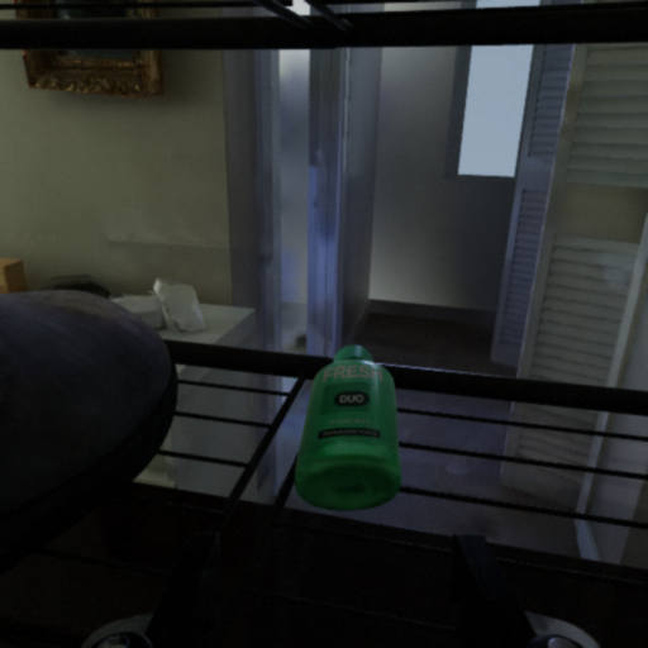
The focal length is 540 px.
> Estimate depth: the spot at [117, 406]. (in cm) Use a full sentence.
The range from the camera to the spot at [117, 406] is 19.4 cm.
> From the camera's point of view, which is nearer: the spot at [76, 311] or the spot at [225, 138]? Use a full sentence.
For the spot at [76, 311] versus the spot at [225, 138], closer to the camera is the spot at [76, 311].
> For this image, is the camera closer to the spot at [285, 638] or not, when compared with the black metal shoe rack at [454, 32]? Return a boolean.
false
> Looking at this photo, what's the depth of the spot at [24, 329] (cm)? Use a full sentence.
The camera is separated from the spot at [24, 329] by 17.2 cm.
